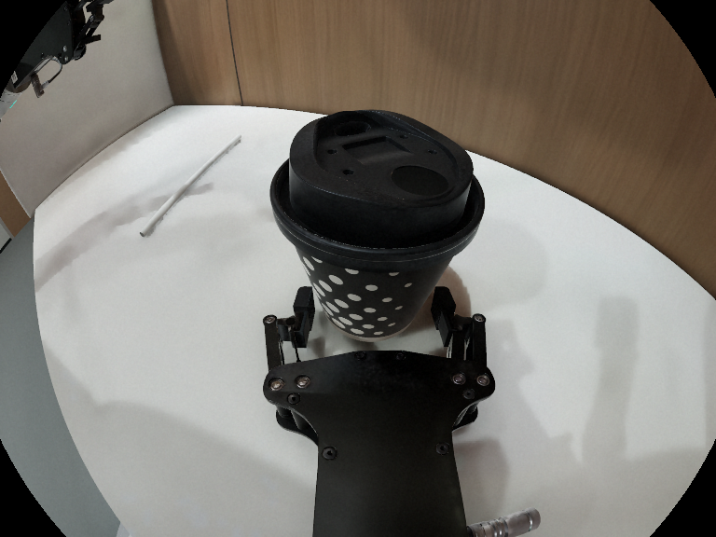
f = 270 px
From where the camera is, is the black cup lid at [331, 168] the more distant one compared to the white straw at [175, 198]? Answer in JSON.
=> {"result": false}
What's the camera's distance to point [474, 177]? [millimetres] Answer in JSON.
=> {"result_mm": 109}
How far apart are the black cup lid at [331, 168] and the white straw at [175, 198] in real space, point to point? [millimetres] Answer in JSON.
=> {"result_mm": 255}
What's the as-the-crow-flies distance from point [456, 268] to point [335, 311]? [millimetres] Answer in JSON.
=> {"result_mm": 106}
